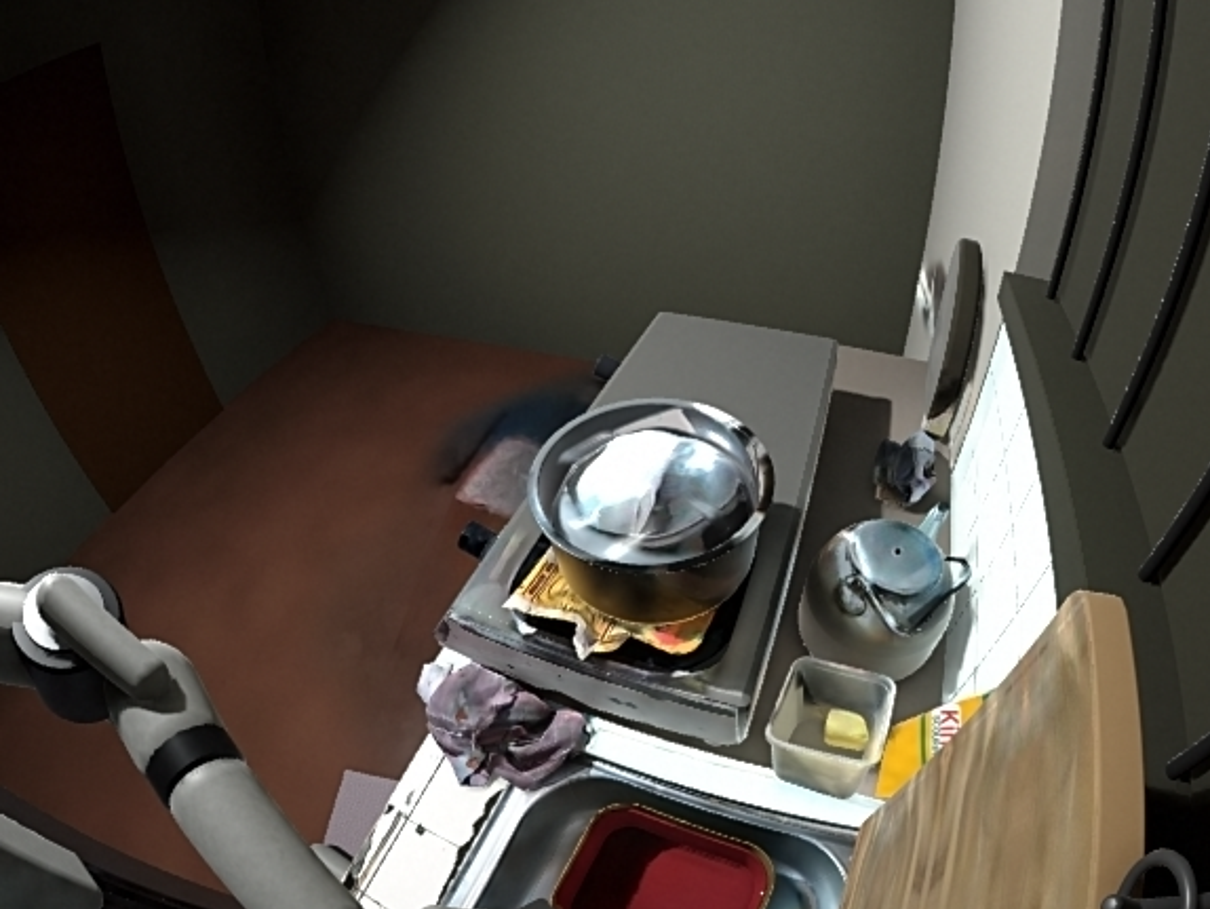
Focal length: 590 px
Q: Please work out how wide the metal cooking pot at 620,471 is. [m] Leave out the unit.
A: 0.22
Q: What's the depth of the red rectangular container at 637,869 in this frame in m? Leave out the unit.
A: 0.53
